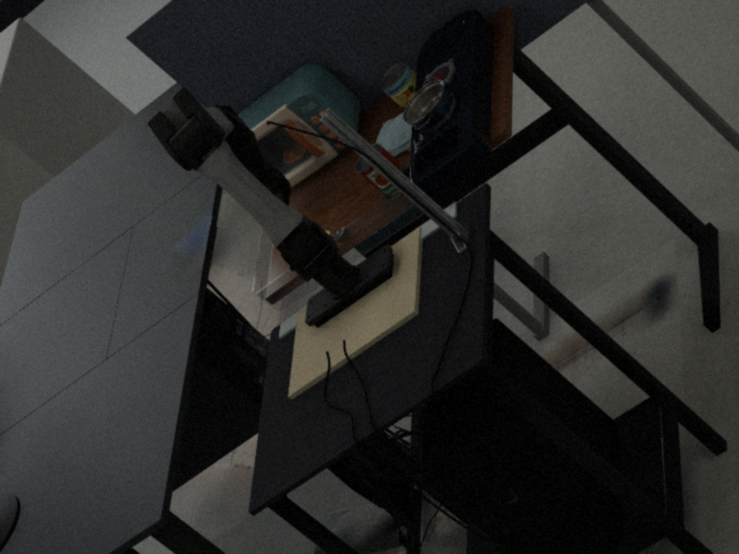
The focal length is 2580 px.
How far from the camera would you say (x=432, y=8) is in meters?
4.867

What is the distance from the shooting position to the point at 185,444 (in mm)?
5131

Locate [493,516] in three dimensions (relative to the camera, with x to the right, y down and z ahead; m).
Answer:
(0.210, 0.408, 4.381)

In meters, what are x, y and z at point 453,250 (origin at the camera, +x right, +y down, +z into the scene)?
(0.144, -0.045, 4.404)

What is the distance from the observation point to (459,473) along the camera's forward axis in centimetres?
432.1

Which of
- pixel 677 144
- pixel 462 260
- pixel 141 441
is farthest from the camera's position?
pixel 677 144

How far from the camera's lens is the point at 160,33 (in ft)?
16.192

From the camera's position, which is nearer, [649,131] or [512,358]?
[512,358]

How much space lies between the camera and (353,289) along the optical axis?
4507 millimetres

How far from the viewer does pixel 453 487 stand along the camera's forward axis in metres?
4.342

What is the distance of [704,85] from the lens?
18.188 ft

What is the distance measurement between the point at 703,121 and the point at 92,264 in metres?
1.324

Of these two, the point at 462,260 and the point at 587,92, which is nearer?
the point at 462,260

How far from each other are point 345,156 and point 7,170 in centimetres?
186.0

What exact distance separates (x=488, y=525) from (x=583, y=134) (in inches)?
35.87

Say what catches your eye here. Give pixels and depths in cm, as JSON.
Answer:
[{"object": "dark blue toy stove", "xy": [453, 49], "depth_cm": 477.6}, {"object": "silver pot", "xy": [431, 113], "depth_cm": 460.5}]

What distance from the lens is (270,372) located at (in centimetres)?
461.6

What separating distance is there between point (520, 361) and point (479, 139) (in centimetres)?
39.3
